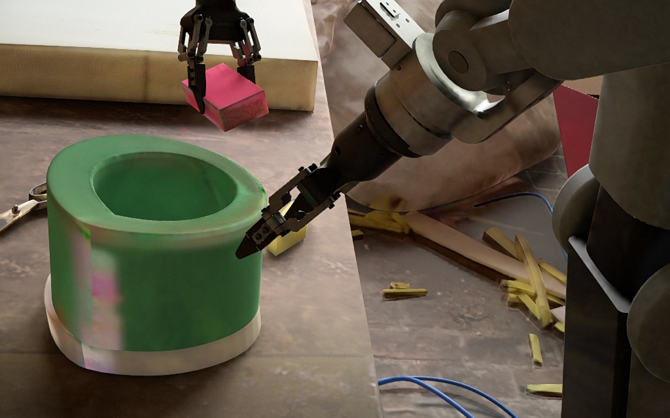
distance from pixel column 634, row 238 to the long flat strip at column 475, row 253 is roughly 1.73 meters
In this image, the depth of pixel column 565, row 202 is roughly 1.18 meters.
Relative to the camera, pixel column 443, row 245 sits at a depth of 2.79 meters.
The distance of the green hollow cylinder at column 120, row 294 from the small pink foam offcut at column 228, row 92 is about 0.33 meters.
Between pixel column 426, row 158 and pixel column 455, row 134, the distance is 2.01 meters.
